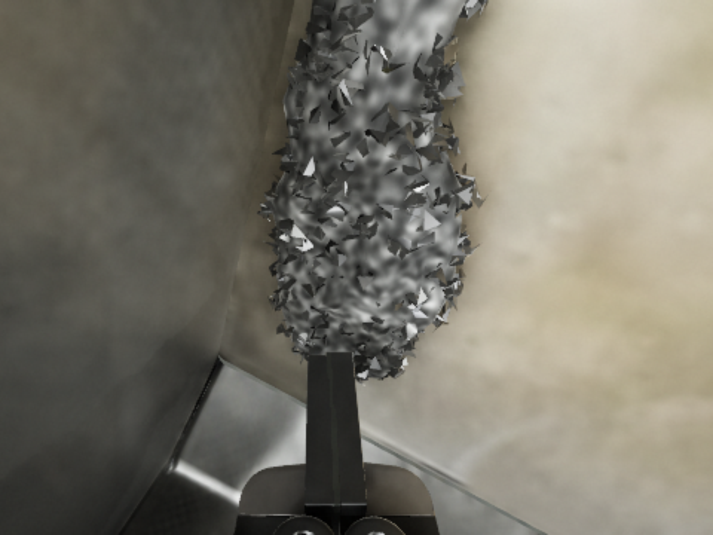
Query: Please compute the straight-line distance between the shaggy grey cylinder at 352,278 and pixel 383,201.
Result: roughly 1.0 inches
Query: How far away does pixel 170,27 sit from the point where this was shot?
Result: roughly 2.6 inches
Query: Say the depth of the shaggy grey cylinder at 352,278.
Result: roughly 4.7 inches
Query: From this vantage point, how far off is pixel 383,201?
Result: roughly 4.1 inches
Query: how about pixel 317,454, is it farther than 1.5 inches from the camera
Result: yes
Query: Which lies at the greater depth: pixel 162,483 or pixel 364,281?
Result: pixel 162,483
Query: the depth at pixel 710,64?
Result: roughly 3.6 inches
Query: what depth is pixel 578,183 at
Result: roughly 4.3 inches
